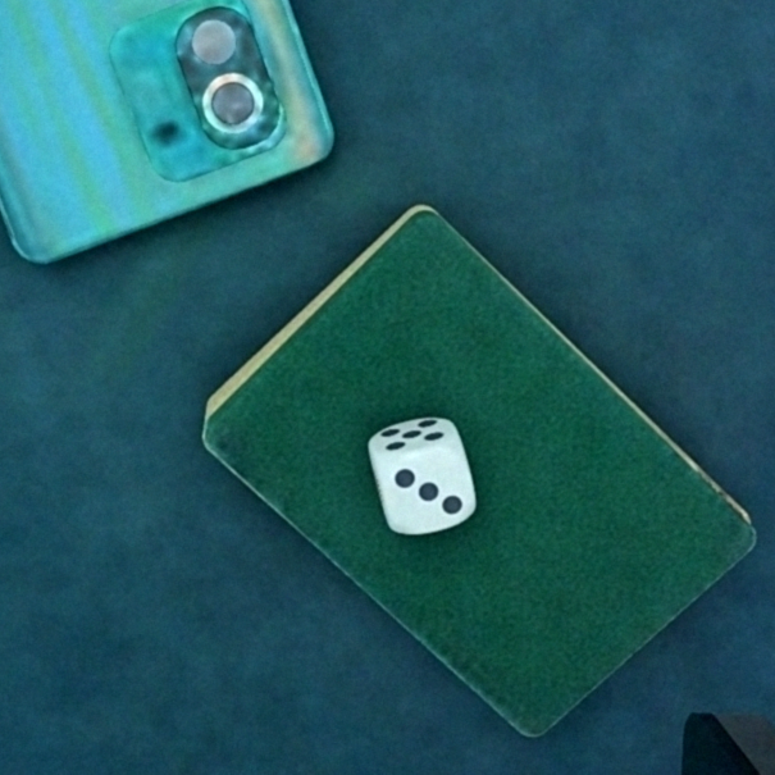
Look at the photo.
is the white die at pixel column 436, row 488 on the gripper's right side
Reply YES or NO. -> YES
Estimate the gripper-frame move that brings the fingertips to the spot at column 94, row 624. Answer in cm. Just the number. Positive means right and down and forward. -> -4.2, 4.2, 16.5
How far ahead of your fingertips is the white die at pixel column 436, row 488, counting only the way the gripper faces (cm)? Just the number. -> 11.8
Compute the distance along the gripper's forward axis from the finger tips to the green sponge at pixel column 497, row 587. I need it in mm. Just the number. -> 140
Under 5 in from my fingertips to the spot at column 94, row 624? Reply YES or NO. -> NO
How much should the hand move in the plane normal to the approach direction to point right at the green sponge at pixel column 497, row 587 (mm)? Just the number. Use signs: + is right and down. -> 47, 24
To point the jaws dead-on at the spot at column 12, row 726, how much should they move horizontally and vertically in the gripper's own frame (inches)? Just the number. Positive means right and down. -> -2.4, 2.7
